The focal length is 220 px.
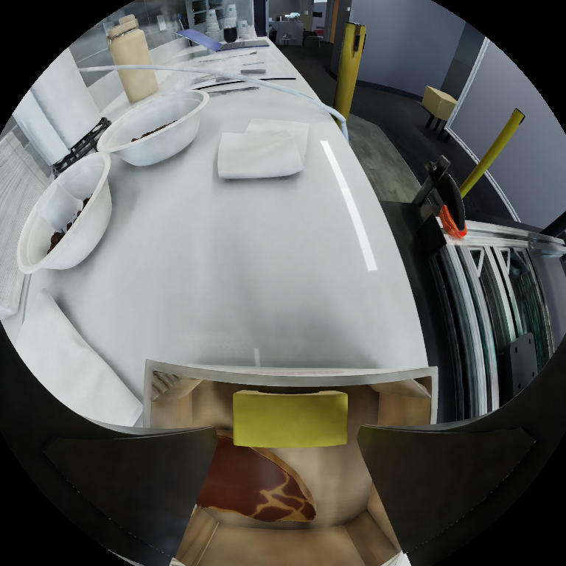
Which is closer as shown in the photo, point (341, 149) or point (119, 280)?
point (119, 280)

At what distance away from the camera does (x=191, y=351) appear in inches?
5.48

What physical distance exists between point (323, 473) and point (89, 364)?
0.620ft

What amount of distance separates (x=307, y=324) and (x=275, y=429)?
0.241 feet

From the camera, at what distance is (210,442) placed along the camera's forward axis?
8.0cm

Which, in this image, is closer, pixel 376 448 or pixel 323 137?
pixel 376 448

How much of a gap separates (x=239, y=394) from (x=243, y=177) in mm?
181

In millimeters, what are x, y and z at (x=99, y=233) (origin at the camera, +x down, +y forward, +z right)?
(-49, 160, -181)

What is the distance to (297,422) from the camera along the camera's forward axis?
0.316 feet

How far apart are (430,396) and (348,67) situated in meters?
0.801

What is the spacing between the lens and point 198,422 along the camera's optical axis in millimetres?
117

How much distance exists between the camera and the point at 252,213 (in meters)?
0.183

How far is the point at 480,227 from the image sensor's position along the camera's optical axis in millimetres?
195

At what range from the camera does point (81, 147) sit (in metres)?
0.212

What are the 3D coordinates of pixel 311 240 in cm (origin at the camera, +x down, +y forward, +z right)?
(-3.4, 17.3, 2.3)

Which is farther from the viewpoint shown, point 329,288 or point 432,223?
point 432,223

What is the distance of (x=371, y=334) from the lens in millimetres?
146
